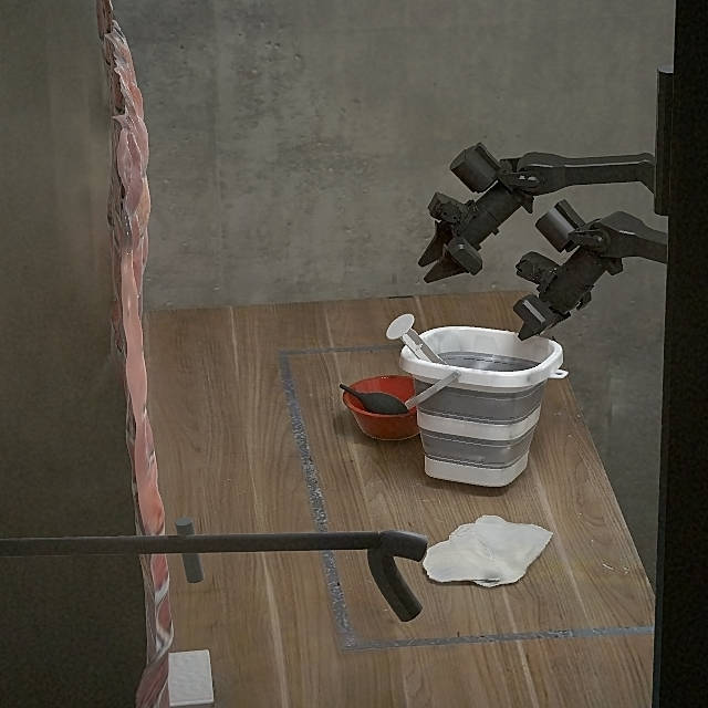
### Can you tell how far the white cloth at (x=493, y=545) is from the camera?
about 4.09m

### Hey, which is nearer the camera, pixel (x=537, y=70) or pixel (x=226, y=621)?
pixel (x=226, y=621)

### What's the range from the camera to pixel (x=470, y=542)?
about 4.08m

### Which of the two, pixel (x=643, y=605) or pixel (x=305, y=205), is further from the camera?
pixel (x=305, y=205)

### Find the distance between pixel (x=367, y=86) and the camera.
about 4.86m

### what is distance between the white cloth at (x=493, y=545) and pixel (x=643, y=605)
about 0.27m

